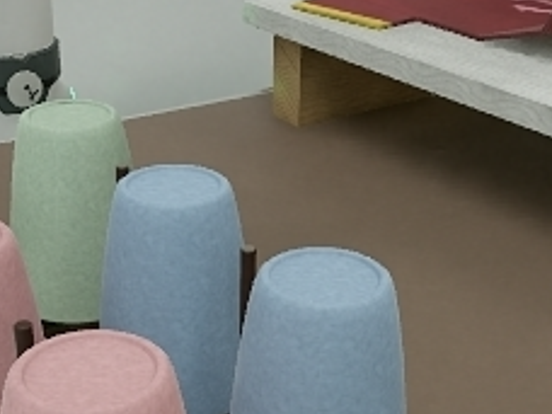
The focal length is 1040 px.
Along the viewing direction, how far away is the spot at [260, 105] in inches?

About 39.8 inches

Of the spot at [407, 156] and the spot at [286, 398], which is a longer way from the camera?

The spot at [407, 156]

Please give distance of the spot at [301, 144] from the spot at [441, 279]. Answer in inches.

About 10.4 inches

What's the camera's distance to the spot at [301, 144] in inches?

About 36.1 inches

